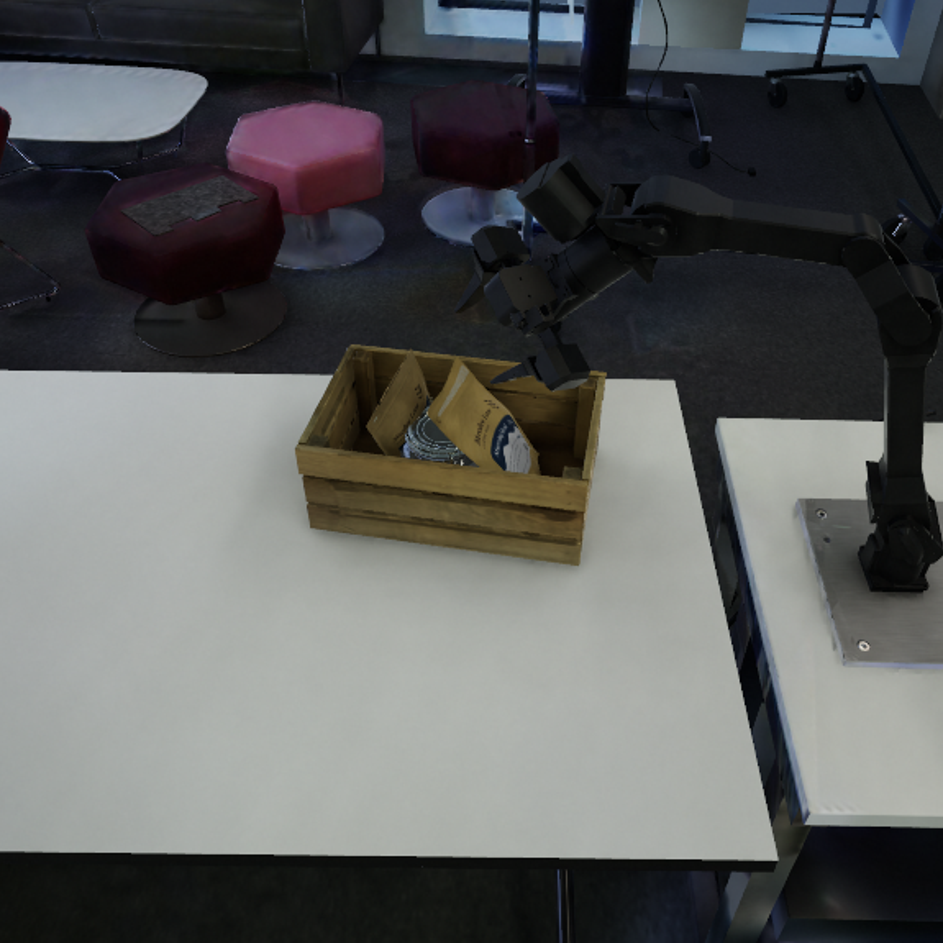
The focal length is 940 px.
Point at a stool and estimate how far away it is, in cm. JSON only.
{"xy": [189, 264], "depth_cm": 248.3}
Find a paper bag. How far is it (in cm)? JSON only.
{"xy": [384, 425], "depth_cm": 118.0}
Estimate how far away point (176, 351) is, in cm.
271.2
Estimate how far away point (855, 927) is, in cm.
140.2
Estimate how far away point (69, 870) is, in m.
1.60
